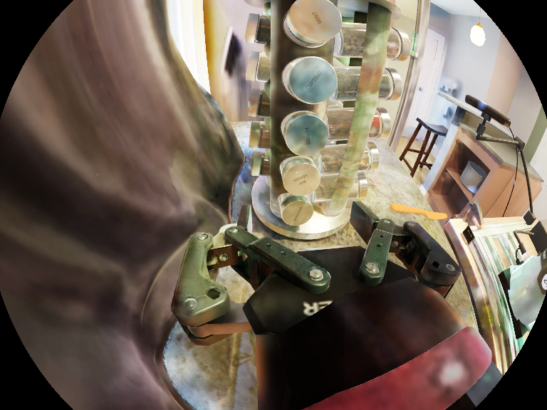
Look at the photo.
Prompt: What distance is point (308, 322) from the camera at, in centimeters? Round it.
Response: 4 centimeters

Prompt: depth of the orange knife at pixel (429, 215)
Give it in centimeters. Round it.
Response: 35 centimeters

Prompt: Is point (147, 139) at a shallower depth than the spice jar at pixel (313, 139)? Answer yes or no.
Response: No

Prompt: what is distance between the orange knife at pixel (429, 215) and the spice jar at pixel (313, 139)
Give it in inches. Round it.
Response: 14 inches

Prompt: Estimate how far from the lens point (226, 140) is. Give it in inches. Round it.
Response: 19 inches

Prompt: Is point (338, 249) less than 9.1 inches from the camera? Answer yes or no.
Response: Yes

